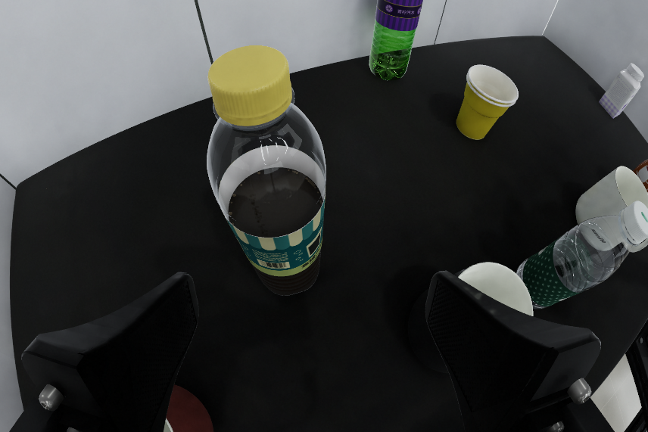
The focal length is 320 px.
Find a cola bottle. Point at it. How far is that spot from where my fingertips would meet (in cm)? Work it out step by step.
Where the fingertips would meet: pixel (312, 295), depth ≈ 12.1 cm
Cola bottle: pixel (270, 160), depth ≈ 12.6 cm
Ahead = object depth - fingertip depth = 12.6 - 12.1 = 0.5 cm
Right of the fingertips ≈ -1.7 cm
Down from the fingertips ≈ -5.3 cm
Straight-line distance = sqrt(ahead^2 + right^2 + down^2) = sqrt(0.5^2 + (-1.7)^2 + (-5.3)^2) = 5.6 cm
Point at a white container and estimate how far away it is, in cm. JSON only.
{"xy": [615, 105], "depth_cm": 42.6}
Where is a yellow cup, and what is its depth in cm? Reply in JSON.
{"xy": [503, 90], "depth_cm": 35.9}
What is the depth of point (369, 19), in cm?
43.2
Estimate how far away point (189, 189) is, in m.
0.37
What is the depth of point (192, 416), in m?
0.20
